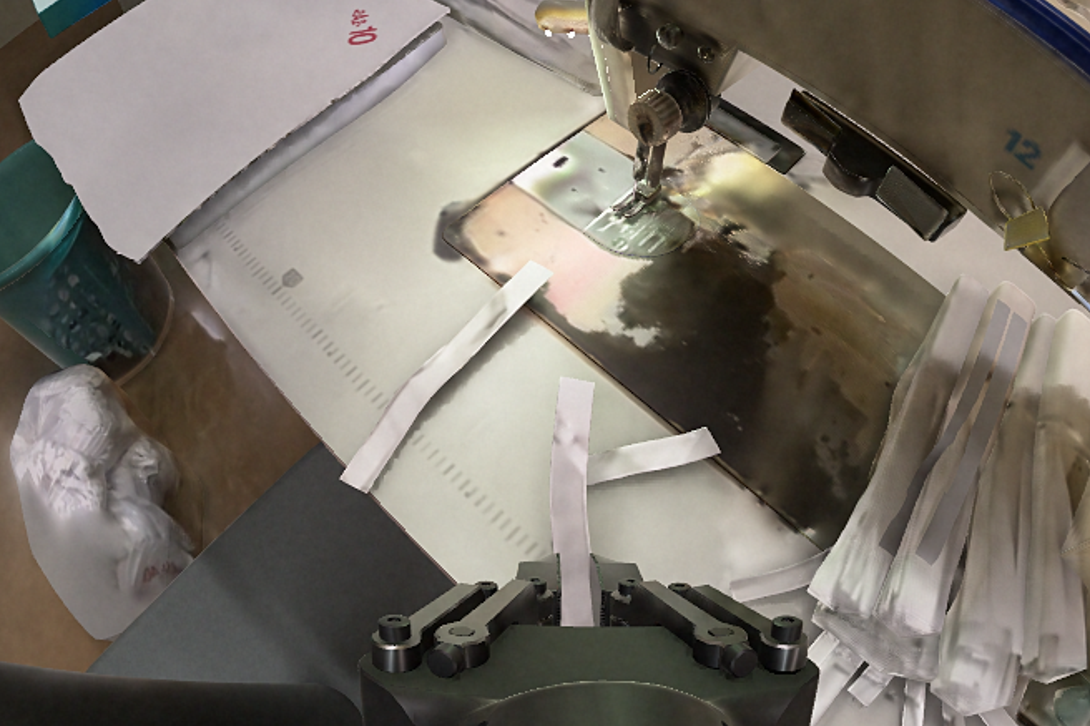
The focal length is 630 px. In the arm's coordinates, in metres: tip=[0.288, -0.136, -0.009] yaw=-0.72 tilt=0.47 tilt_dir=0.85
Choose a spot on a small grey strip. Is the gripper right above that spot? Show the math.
Small grey strip: pixel (992, 406)
Spot straight below the gripper: (570, 571)
Gap right in the picture ≈ 0.191 m
Gap up in the picture ≈ 0.057 m
Picture right, in the arm's axes = (cos(yaw), sin(yaw)) = (cos(-0.72), sin(-0.72)) = (0.752, -0.659)
Picture up, in the arm's axes = (-sin(yaw), cos(yaw)) = (0.659, 0.752)
Move = gap right × picture right + gap up × picture up = 0.191 × (0.752, -0.659) + 0.057 × (0.659, 0.752) = (0.181, -0.083) m
Goal = tip + move = (0.288, -0.136) + (0.181, -0.083) = (0.469, -0.219) m
Length of the move = √(0.181² + (-0.083)²) = 0.199 m
Lined up (within 0.02 m)? 0.199 ≥ 0.02, so no
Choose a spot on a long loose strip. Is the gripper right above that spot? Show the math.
Long loose strip: pixel (451, 363)
Spot straight below the gripper: (570, 571)
Gap right in the picture ≈ -0.056 m
Gap up in the picture ≈ 0.092 m
Picture right, in the arm's axes = (cos(yaw), sin(yaw)) = (cos(-0.72), sin(-0.72)) = (0.752, -0.659)
Picture up, in the arm's axes = (-sin(yaw), cos(yaw)) = (0.659, 0.752)
Move = gap right × picture right + gap up × picture up = -0.056 × (0.752, -0.659) + 0.092 × (0.659, 0.752) = (0.019, 0.106) m
Goal = tip + move = (0.288, -0.136) + (0.019, 0.106) = (0.307, -0.030) m
Length of the move = √(0.019² + 0.106²) = 0.108 m
Lined up (within 0.02 m)? 0.108 ≥ 0.02, so no
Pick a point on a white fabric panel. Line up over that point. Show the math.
White fabric panel: pixel (213, 57)
Spot straight below the gripper: (570, 571)
Gap right in the picture ≈ -0.276 m
Gap up in the picture ≈ 0.342 m
Picture right, in the arm's axes = (cos(yaw), sin(yaw)) = (cos(-0.72), sin(-0.72)) = (0.752, -0.659)
Picture up, in the arm's axes = (-sin(yaw), cos(yaw)) = (0.659, 0.752)
Move = gap right × picture right + gap up × picture up = -0.276 × (0.752, -0.659) + 0.342 × (0.659, 0.752) = (0.018, 0.439) m
Goal = tip + move = (0.288, -0.136) + (0.018, 0.439) = (0.306, 0.303) m
Length of the move = √(0.018² + 0.439²) = 0.439 m
Lined up already (within 0.02 m)? 0.439 ≥ 0.02, so no
